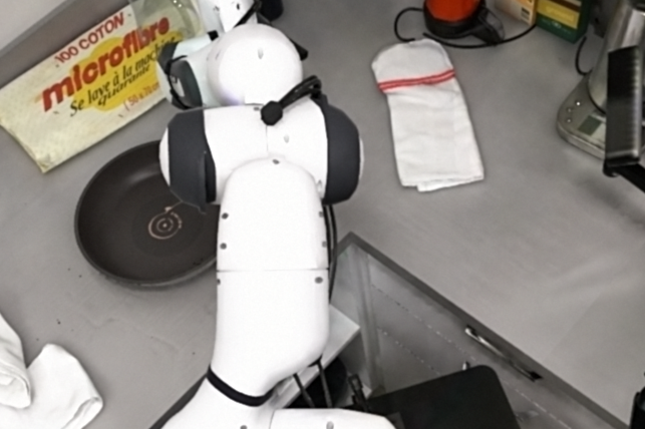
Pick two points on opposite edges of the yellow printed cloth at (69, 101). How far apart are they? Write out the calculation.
True size ≈ 33.5 cm
Opposite edges: (15, 138), (149, 49)
Size in the image = √((149 - 15)² + (138 - 49)²) = 161 px
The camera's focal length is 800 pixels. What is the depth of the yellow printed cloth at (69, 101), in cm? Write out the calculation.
Distance = focal length × true size / size in the image = 800 × 33.5 / 161 = 166.5 cm
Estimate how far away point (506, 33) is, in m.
1.60
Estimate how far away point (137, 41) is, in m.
1.72
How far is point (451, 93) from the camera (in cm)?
152.4
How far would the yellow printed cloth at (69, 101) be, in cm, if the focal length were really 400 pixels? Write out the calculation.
Distance = focal length × true size / size in the image = 400 × 33.5 / 161 = 83.2 cm
